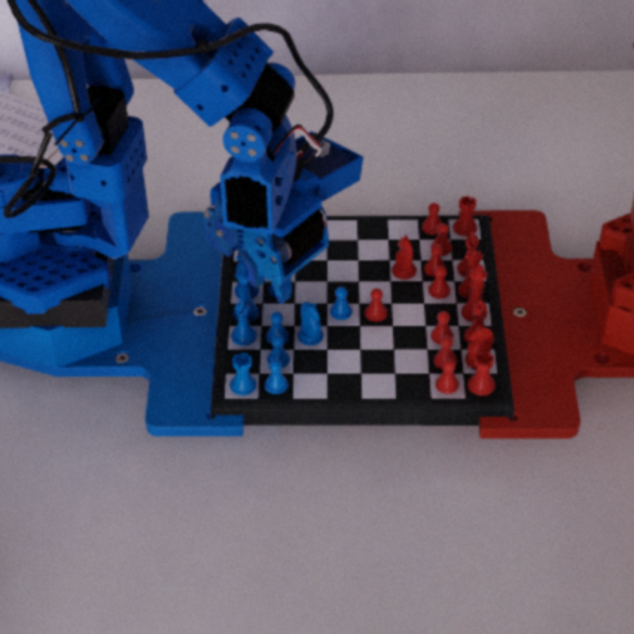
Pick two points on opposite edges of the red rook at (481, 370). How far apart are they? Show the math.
True span: about 2.9 cm
Opposite edges: (481, 351), (481, 395)
Span in the image = 395 - 351 = 44 px
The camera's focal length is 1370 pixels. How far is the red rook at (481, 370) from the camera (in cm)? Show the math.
Depth = focal length * true span / span in the image = 1370 * 2.9 / 44 = 90.3 cm
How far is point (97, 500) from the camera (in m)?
0.835
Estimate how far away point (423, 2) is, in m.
1.091
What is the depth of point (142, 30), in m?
0.720
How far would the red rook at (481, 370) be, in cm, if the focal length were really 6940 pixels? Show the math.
Depth = focal length * true span / span in the image = 6940 * 2.9 / 44 = 457.4 cm
